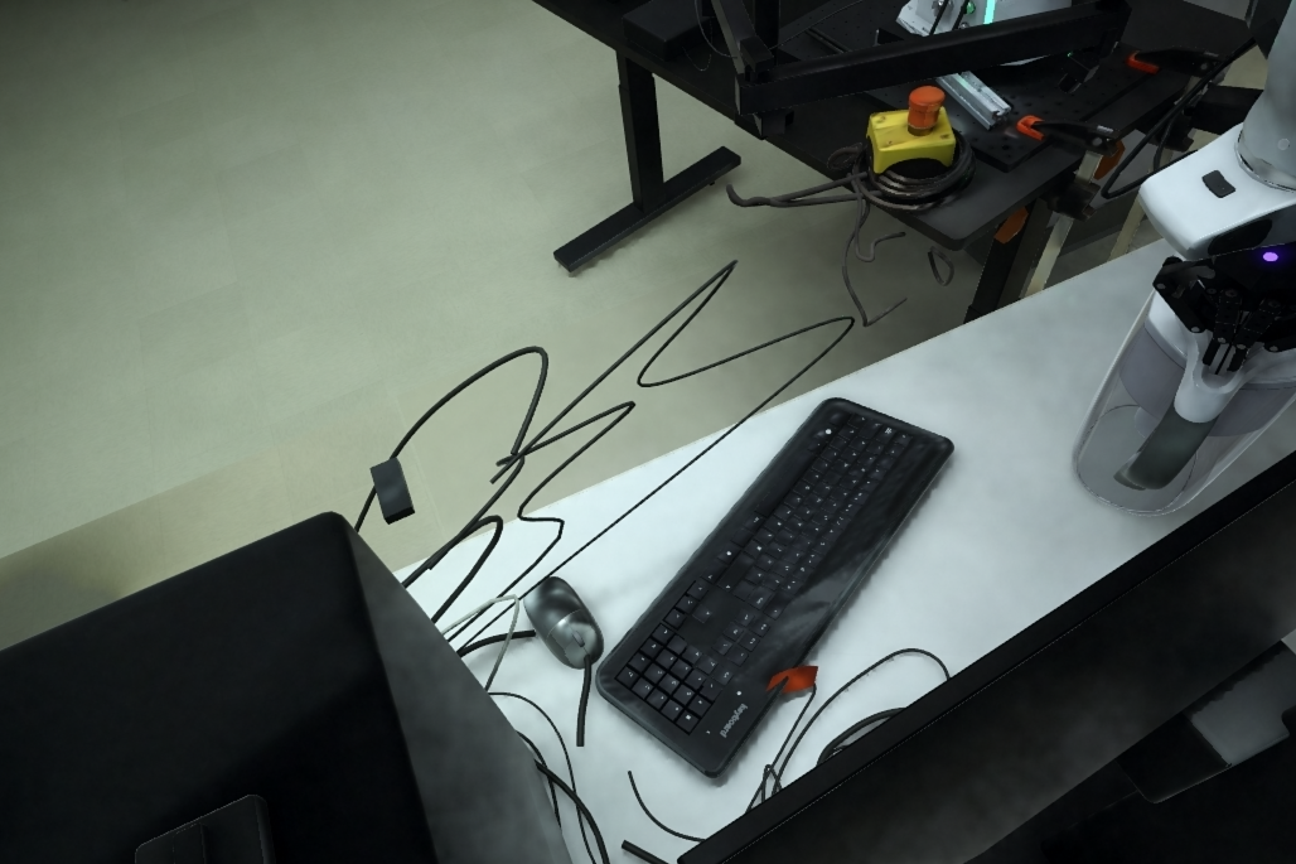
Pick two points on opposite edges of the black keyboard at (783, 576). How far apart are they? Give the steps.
Real size ≈ 15.9 cm
Endpoints: (715, 527), (836, 614)
Size in pixels = sqrt((836 - 715)^2 + (614 - 527)^2) = 149 px
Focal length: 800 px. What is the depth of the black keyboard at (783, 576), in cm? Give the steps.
Depth = focal length * real size / size in pixels = 800 * 15.9 / 149 = 85.4 cm
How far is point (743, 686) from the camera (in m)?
0.77
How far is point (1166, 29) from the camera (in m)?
1.13
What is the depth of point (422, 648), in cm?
46.2
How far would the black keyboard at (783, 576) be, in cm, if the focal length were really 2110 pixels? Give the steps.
Depth = focal length * real size / size in pixels = 2110 * 15.9 / 149 = 225.2 cm
